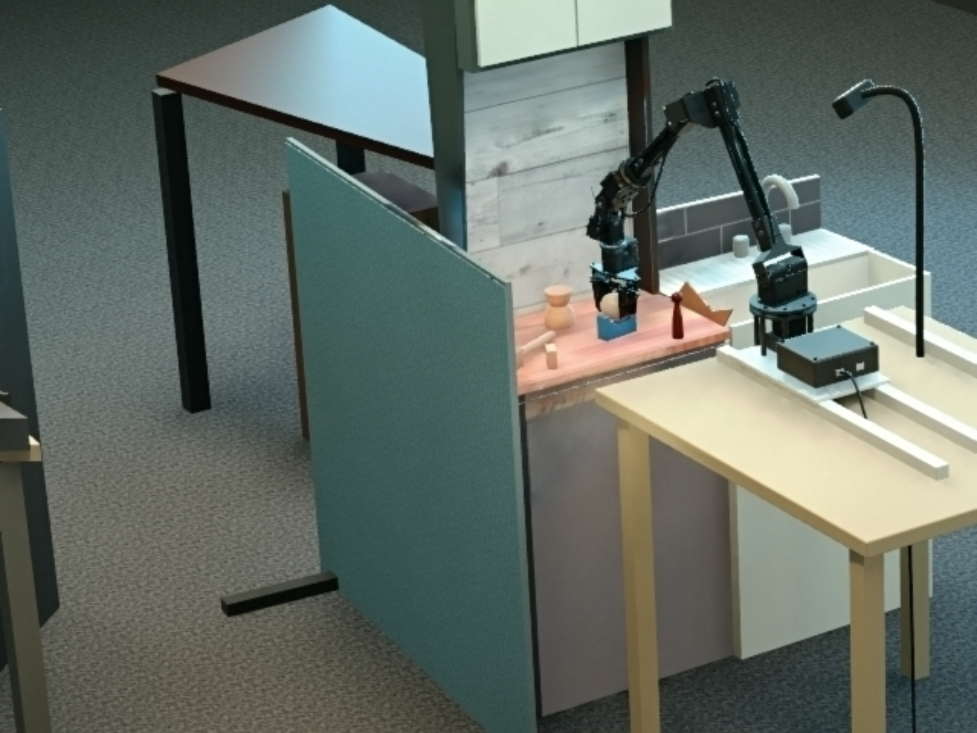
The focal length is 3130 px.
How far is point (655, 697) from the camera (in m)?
4.363
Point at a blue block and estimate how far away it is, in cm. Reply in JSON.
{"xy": [603, 327], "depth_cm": 448.1}
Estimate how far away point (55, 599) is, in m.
4.982
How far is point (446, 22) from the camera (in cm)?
434.8
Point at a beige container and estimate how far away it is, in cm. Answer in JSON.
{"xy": [562, 318], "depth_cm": 453.4}
